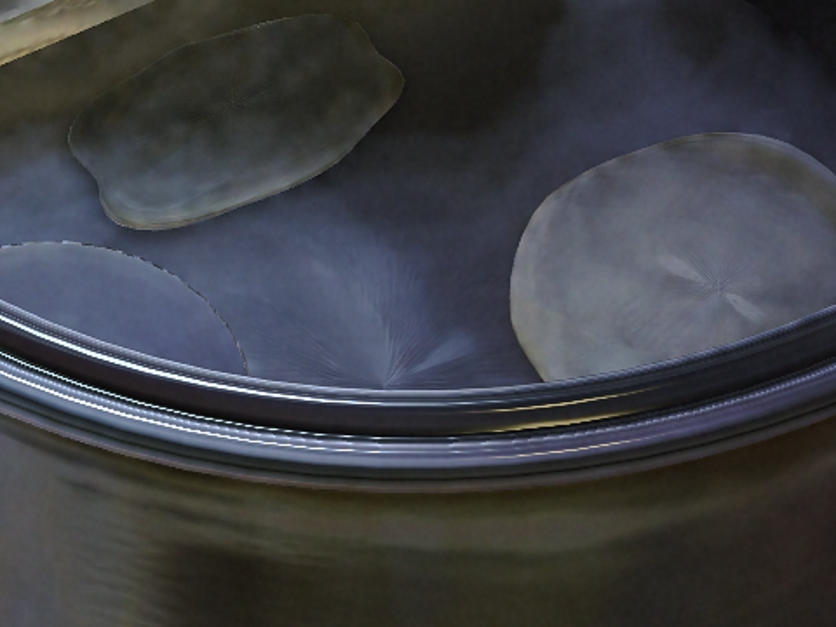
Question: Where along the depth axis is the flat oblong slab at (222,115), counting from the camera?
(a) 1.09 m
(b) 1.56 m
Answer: b

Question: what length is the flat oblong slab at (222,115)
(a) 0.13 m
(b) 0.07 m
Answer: a

